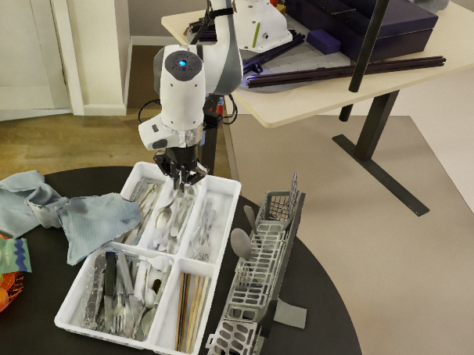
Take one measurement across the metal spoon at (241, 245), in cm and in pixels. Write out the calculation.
Physical span ≈ 5.6 cm
Edges: (241, 229), (241, 257)
Span in pixels = 257 − 229 = 28 px
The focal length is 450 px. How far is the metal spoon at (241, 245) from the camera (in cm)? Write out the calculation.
Distance from the camera = focal length × physical span / span in pixels = 450 × 5.6 / 28 = 90.0 cm
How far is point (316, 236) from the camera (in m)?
2.087
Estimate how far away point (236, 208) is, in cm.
118.5
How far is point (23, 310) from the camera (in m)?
0.939
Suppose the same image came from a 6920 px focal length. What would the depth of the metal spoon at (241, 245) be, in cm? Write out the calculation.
Distance from the camera = focal length × physical span / span in pixels = 6920 × 5.6 / 28 = 1384.0 cm
